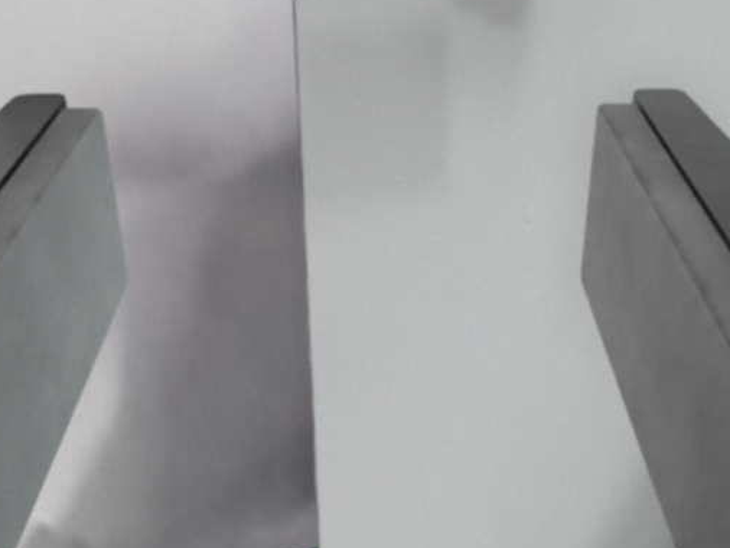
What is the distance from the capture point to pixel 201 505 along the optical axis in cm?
14.9

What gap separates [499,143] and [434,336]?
2.7cm

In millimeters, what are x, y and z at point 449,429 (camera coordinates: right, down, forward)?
(11, 21, 135)

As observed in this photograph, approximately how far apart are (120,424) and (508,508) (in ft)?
0.18

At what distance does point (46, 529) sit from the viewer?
149 millimetres

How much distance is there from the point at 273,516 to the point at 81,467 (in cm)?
2.9

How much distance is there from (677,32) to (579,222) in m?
0.03

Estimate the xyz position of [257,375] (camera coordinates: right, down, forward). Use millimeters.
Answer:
(-15, 14, 137)

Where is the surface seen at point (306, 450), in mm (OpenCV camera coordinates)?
(-8, 25, 145)

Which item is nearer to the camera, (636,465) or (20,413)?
(20,413)

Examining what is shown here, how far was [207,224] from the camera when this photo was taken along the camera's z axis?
0.406 ft

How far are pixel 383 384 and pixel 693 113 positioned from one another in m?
0.06

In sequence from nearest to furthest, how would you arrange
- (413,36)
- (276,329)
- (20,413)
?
1. (20,413)
2. (413,36)
3. (276,329)

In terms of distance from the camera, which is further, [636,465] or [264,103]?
[636,465]

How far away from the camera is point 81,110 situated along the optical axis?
83 millimetres

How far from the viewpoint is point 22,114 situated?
0.08 metres

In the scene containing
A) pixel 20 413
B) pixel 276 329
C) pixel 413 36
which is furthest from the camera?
pixel 276 329

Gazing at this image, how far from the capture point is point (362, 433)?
0.439ft

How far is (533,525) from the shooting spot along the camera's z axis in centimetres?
14.5

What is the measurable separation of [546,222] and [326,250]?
0.03 m

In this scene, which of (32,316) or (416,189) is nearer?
(32,316)

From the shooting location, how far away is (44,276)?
0.07 metres

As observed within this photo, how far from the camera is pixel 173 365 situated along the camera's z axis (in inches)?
5.31
